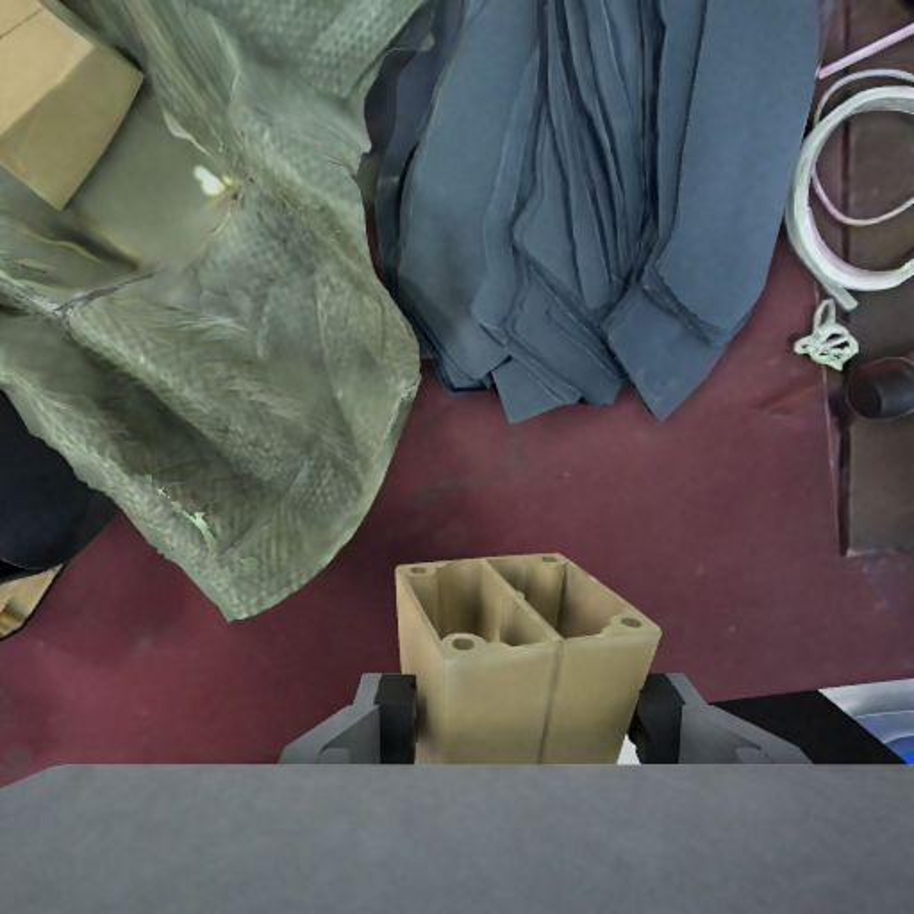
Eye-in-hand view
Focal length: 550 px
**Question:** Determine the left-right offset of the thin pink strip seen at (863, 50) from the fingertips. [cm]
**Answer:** right by 17.8

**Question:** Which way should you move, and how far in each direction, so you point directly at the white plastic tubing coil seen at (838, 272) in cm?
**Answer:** right by 17.1, up by 13.7

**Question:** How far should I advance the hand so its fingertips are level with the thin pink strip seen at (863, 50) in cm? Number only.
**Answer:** 15.0

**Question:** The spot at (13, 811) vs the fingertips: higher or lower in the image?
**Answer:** lower

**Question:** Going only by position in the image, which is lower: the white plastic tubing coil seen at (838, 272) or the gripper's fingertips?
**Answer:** the gripper's fingertips

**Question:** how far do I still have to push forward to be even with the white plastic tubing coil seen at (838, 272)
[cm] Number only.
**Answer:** 14.2

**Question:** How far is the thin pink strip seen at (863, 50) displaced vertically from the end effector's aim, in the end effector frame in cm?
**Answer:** up by 24.1

